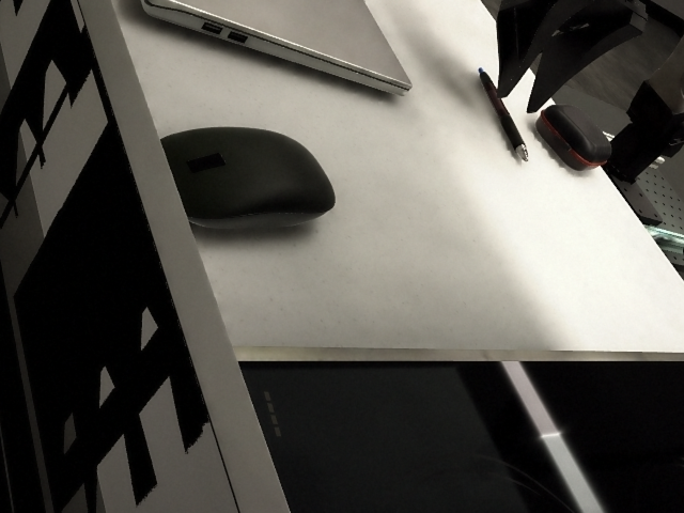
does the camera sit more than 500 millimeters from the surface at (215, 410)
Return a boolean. false
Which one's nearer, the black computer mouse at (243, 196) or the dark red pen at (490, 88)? the black computer mouse
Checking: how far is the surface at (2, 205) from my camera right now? 350 millimeters
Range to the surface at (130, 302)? 245 millimeters
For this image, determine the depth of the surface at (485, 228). 598 millimeters
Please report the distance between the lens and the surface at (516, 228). 629 millimeters
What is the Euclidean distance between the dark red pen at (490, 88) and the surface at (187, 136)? 431 millimeters
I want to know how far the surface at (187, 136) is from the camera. 425 millimeters
